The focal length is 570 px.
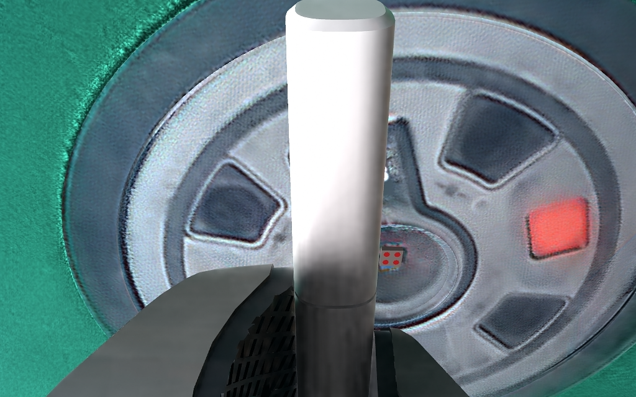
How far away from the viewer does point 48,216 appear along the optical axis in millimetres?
205

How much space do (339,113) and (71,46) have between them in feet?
0.438

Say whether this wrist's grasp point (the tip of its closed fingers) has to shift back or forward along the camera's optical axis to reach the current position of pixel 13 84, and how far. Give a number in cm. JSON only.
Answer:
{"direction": "forward", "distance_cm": 7.9}

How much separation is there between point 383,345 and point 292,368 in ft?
0.060

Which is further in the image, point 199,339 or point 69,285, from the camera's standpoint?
point 69,285

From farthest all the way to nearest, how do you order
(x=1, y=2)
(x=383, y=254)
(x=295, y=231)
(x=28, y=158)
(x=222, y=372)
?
(x=383, y=254), (x=28, y=158), (x=1, y=2), (x=295, y=231), (x=222, y=372)

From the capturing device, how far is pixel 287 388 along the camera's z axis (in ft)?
0.219

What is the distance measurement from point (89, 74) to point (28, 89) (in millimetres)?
20

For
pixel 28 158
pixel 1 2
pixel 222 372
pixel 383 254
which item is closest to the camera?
pixel 222 372

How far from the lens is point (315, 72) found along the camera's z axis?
5.9cm

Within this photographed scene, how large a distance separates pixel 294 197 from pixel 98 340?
0.208 metres

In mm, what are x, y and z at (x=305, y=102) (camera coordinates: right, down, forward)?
(-1, -10, 61)

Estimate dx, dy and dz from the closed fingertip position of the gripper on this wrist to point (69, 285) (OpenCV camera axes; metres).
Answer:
(-0.100, 0.011, 0.131)

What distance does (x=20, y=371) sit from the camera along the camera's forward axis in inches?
10.16

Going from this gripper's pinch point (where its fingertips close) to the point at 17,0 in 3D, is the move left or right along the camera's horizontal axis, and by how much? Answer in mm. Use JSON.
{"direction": "left", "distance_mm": 86}

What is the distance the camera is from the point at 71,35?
16.4 centimetres

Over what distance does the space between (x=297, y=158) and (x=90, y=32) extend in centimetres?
12.4

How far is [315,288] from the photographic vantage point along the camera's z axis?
0.245 ft

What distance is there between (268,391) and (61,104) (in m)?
0.146

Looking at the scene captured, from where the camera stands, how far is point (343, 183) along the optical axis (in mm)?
66

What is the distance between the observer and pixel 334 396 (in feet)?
0.281

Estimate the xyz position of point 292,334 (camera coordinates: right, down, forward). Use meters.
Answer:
(-0.003, 0.015, 0.064)

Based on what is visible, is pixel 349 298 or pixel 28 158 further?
pixel 28 158

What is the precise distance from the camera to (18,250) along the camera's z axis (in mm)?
214

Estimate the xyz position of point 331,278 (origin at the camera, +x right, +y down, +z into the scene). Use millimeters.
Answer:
(2, 10, 73)

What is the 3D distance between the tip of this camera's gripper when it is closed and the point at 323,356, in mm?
14
